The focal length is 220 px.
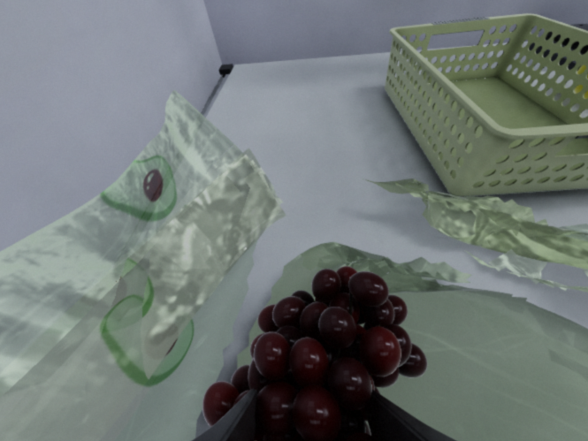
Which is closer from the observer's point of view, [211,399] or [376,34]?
[211,399]

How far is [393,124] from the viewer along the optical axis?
32.3 centimetres

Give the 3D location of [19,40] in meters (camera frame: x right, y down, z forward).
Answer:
(-0.208, -0.137, 0.165)

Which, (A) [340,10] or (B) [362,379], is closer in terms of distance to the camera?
(B) [362,379]

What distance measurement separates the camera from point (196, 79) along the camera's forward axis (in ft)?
1.41

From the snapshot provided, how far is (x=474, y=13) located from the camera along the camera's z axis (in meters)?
0.48

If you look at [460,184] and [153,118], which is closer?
[460,184]

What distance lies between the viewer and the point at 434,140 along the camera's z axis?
0.804ft

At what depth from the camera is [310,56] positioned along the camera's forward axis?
547 millimetres

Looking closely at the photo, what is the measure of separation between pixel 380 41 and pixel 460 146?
482mm

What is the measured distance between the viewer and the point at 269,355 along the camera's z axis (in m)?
0.10

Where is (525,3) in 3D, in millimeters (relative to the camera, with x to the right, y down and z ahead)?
(494, -464, 462)

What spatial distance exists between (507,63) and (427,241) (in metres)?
0.39

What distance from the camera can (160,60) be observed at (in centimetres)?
32.4

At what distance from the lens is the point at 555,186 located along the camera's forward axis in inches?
8.39

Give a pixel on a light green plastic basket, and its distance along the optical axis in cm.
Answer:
(533, 136), 15.4 cm

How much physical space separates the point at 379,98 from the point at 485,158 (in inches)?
9.76

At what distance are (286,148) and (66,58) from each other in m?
0.23
